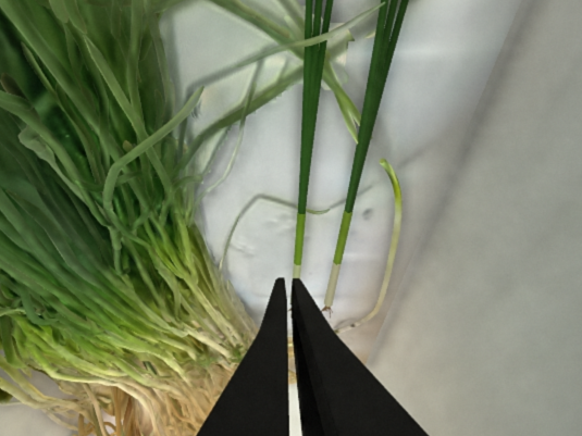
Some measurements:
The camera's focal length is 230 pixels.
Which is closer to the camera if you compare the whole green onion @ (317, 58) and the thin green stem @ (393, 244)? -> whole green onion
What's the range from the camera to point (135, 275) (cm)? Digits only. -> 15.8
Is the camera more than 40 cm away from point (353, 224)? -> no
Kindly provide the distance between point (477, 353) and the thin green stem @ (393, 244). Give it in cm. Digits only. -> 7.9
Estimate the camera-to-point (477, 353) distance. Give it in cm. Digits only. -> 14.0
